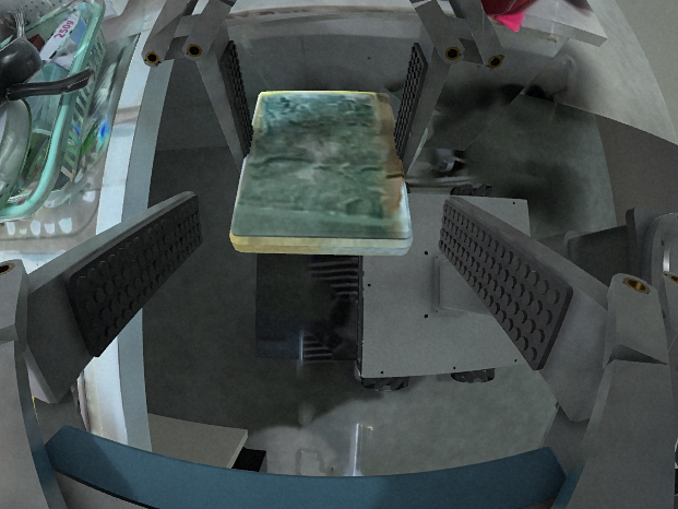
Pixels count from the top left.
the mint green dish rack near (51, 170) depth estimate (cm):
25
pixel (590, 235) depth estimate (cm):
35
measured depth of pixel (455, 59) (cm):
10
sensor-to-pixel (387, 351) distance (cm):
92
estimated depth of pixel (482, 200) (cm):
97
